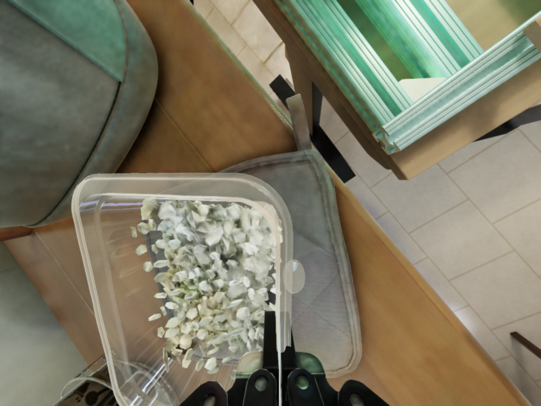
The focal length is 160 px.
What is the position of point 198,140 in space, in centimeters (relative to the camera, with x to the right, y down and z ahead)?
(-7.2, -6.2, 16.3)

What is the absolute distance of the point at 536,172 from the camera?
741mm

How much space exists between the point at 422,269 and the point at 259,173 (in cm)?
120.7

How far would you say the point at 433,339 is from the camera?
0.441 ft

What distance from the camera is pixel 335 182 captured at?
0.448 feet

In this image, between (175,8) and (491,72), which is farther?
(491,72)

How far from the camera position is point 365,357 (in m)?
0.152

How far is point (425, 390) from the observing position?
14.2cm

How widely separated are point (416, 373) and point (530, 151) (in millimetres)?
1257

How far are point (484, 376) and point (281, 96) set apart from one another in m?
0.989

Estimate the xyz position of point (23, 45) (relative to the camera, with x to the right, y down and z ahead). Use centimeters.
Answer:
(-13.8, -8.8, 9.2)

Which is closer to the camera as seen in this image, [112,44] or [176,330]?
[112,44]

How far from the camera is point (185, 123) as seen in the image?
0.164m

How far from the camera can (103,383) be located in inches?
7.36

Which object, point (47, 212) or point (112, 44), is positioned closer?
point (112, 44)

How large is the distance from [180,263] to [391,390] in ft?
0.724

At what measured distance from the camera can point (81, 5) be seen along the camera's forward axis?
10.2 centimetres
